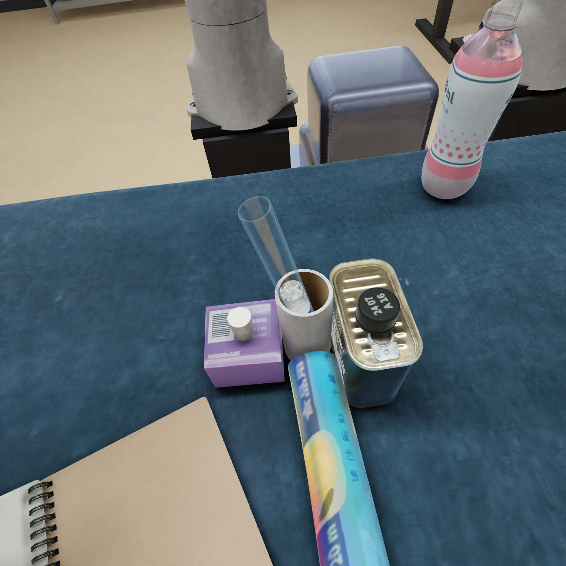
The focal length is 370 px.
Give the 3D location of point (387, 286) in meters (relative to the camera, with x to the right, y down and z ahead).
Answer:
(0.084, 0.003, 0.302)

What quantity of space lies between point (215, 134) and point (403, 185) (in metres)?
0.309

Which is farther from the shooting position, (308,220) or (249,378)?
(308,220)

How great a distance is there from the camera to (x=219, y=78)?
54.1cm

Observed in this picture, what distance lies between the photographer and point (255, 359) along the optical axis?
1.040 feet

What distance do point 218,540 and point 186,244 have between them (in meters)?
0.314

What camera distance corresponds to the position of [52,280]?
446 millimetres

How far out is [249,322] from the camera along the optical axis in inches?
12.16

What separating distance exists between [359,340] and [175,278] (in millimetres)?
246

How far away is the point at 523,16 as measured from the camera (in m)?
0.557

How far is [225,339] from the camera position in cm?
33.0

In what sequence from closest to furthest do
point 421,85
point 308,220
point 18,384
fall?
point 18,384
point 308,220
point 421,85

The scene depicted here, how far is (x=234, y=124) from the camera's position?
584 millimetres

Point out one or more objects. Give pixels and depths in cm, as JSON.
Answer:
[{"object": "clear cylinder", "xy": [278, 270], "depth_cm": 25.0}, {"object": "long blue roll", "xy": [342, 536], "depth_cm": 24.3}]

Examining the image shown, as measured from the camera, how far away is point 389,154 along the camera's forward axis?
70.5cm

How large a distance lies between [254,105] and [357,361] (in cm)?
45.9

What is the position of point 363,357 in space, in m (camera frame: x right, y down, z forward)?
(0.058, 0.053, 0.267)

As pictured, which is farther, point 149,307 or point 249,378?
point 149,307
